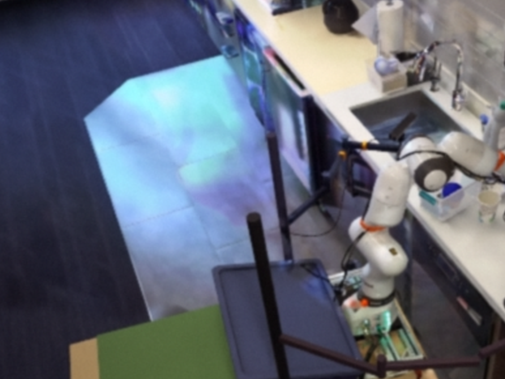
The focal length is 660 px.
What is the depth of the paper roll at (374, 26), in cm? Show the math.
Actual size ≈ 25.9 cm
Endpoints: (353, 27), (403, 25)
Size in pixels = sqrt((403 - 353)^2 + (27 - 25)^2) = 50 px
Depth = focal length * actual size / size in pixels = 660 * 25.9 / 50 = 341.9 cm
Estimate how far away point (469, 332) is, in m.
2.617
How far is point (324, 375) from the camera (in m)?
2.041
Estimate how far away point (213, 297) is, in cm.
361.0
